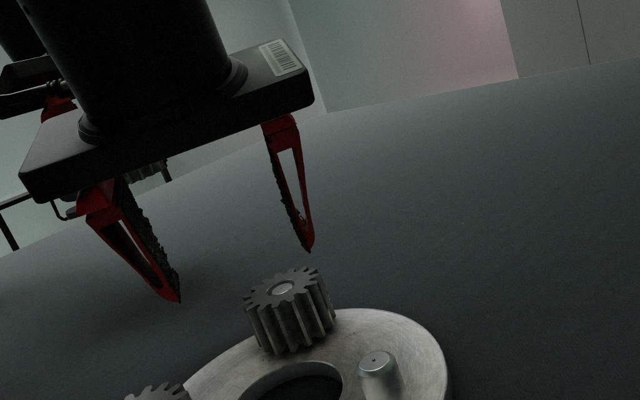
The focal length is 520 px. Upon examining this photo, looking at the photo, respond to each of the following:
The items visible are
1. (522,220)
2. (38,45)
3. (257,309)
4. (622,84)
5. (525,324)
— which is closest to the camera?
(525,324)

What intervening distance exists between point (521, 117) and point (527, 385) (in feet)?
1.379

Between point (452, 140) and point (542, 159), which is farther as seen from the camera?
point (452, 140)

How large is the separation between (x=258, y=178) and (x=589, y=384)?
598 mm

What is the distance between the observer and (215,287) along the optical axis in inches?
15.61

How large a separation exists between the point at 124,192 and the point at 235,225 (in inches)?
12.78

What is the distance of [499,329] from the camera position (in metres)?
0.228

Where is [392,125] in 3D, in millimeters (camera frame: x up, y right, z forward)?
(108, 106, 765)

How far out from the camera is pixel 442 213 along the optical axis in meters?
0.378

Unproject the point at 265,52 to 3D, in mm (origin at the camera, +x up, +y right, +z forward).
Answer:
(60, -22, 213)

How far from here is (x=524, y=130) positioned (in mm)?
506

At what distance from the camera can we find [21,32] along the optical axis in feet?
1.174

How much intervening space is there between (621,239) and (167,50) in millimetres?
231

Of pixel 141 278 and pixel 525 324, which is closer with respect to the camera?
pixel 525 324

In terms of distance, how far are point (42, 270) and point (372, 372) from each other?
2.028 feet

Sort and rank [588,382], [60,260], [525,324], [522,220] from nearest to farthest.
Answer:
[588,382]
[525,324]
[522,220]
[60,260]

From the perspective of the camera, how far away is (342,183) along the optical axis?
0.556m

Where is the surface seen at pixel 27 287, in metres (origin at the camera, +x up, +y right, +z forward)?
(-0.102, -0.339, 0.606)

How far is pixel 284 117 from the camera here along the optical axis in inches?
8.34

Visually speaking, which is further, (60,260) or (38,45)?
(60,260)

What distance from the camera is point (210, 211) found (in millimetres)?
650

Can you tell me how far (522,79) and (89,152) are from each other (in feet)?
2.295

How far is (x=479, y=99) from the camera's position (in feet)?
2.376
